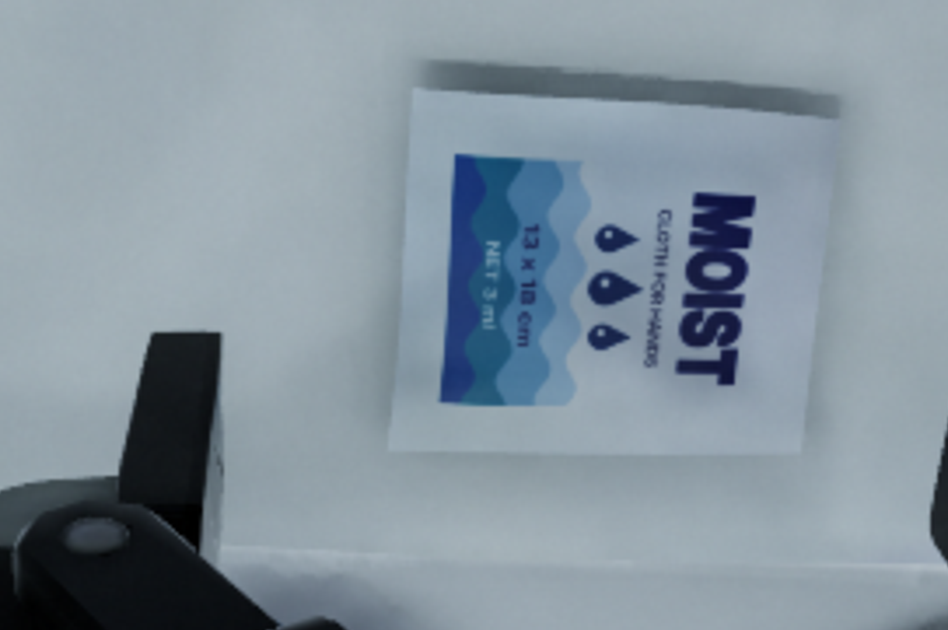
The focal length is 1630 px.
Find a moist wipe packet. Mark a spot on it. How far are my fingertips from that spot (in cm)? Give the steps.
Where the fingertips would meet: pixel (566, 394), depth ≈ 17.3 cm
Moist wipe packet: pixel (508, 313), depth ≈ 22.4 cm
Forward = object depth - fingertip depth = 22.4 - 17.3 = 5.1 cm
Right of the fingertips ≈ 0.0 cm
Down from the fingertips ≈ -0.9 cm
Distance = sqrt(forward^2 + right^2 + down^2) = sqrt(5.1^2 + 0.0^2 + (-0.9)^2) = 5.2 cm
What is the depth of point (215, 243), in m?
0.226
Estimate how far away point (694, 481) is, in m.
0.241
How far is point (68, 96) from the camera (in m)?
0.218
